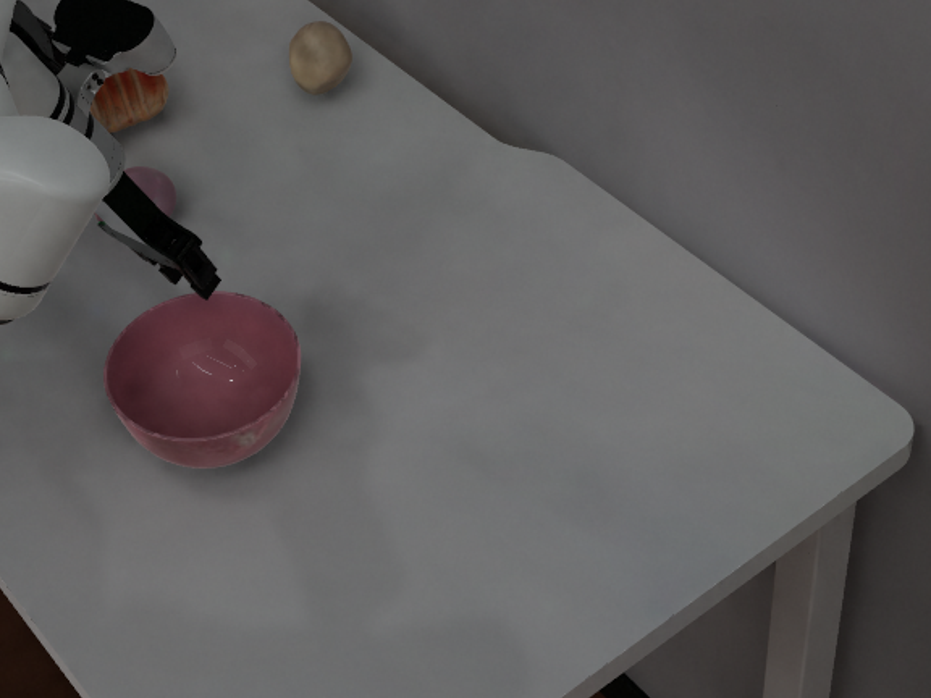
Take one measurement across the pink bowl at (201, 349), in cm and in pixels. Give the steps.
True size ≈ 14.8 cm
Edges: (103, 379), (299, 379)
Apparent size = 299 - 103 = 196 px
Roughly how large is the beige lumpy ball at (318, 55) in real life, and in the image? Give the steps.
True size ≈ 6.2 cm
Edges: (303, 25), (334, 87)
Apparent size = sqrt((334 - 303)^2 + (87 - 25)^2) = 69 px
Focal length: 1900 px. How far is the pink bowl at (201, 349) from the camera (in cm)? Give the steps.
Depth = focal length * true size / apparent size = 1900 * 14.8 / 196 = 143.5 cm
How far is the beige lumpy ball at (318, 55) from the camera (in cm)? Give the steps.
Depth = focal length * true size / apparent size = 1900 * 6.2 / 69 = 170.7 cm
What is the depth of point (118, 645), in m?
1.331
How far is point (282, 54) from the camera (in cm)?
180.0
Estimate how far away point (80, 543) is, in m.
1.402
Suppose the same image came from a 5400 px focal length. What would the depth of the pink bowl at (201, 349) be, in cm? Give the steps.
Depth = focal length * true size / apparent size = 5400 * 14.8 / 196 = 407.8 cm
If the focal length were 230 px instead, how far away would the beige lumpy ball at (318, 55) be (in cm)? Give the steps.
Depth = focal length * true size / apparent size = 230 * 6.2 / 69 = 20.7 cm
